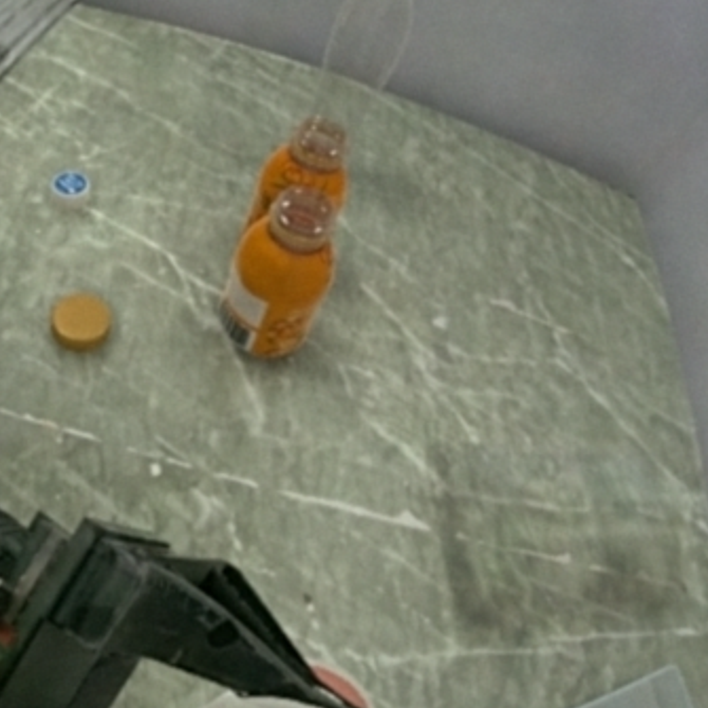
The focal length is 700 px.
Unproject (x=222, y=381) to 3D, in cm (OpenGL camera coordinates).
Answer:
(-8.6, -1.8, -45.1)

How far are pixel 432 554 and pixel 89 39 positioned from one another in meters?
0.594

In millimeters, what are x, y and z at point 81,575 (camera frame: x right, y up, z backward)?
(-54, -43, -125)

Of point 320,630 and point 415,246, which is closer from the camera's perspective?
point 320,630

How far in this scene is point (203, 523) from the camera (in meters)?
0.389

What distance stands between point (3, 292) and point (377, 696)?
1.157 feet

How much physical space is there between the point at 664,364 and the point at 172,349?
462 millimetres

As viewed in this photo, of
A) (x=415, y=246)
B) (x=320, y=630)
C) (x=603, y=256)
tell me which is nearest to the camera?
(x=320, y=630)

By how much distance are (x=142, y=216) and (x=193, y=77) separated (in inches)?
8.55

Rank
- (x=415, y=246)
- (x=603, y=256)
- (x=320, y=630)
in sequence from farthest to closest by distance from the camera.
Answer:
(x=603, y=256), (x=415, y=246), (x=320, y=630)

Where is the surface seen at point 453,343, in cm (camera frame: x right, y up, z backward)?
(7.8, 0.9, -54.6)

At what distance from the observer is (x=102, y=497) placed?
1.232 ft

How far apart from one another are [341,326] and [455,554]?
18.6cm

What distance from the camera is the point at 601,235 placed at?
729 millimetres

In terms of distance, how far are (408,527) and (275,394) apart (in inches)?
4.86

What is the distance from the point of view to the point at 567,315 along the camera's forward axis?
62.1cm

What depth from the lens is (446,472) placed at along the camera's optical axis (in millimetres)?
471

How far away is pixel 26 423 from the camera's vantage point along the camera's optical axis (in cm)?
38.4

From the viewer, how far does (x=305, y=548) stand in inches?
15.84

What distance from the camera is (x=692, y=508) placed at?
0.538 m

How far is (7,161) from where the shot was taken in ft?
1.644
